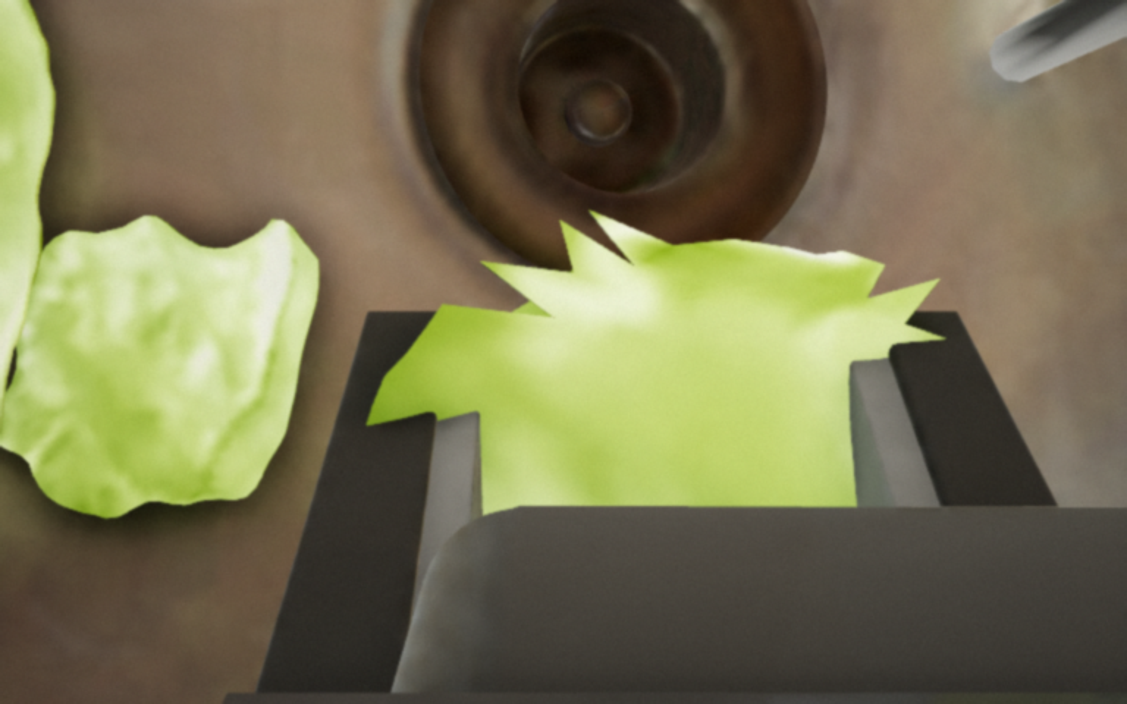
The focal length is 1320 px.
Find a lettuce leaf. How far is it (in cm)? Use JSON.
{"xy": [590, 395], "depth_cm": 10.0}
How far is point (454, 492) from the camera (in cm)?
8.9
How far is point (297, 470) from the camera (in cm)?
23.2
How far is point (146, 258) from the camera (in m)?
0.22
